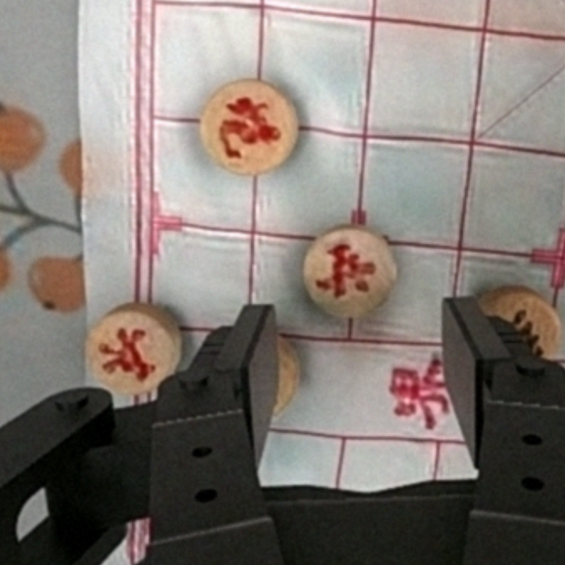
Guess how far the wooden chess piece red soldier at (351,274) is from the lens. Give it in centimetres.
Approximately 17.4 centimetres
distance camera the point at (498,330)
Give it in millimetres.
Approximately 138 millimetres
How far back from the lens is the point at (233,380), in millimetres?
Approximately 122 millimetres
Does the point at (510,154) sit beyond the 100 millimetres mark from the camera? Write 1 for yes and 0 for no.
1
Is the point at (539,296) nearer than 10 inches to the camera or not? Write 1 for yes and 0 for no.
1
